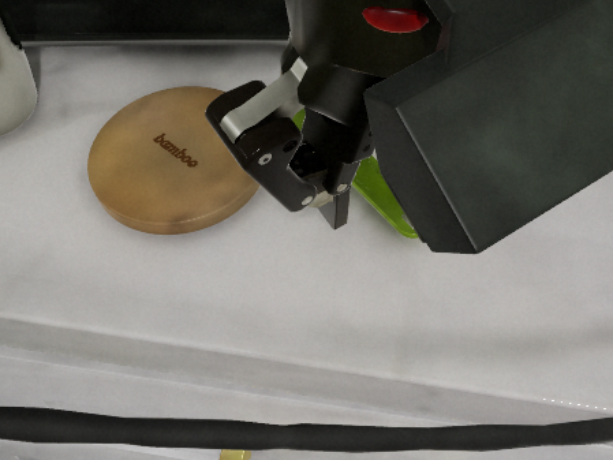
Q1. Camera distance of point column 535, row 245, in m? Answer in a sentence.
A1. Point column 535, row 245 has a depth from the camera of 0.424 meters.

Q2. How far away from the viewer does point column 496, row 459 sit, in m? Answer in a sentence.
A2. Looking through the camera, point column 496, row 459 is about 0.464 meters away.

Q3. How far back from the lens is point column 473, row 223, in m? Answer in a sentence.
A3. Point column 473, row 223 sits 0.186 meters from the camera.

Q4. What's the depth to point column 149, row 344, in m? Answer in a sentence.
A4. Seen from the camera, point column 149, row 344 lies at a depth of 0.420 meters.

Q5. Let me know the depth of point column 384, row 184. Give it in m. Answer in a sentence.
A5. In this image, the depth of point column 384, row 184 is roughly 0.451 meters.

Q6. the depth at point column 404, row 328, in m? Answer in a sentence.
A6. The camera sees point column 404, row 328 at a depth of 0.405 meters.

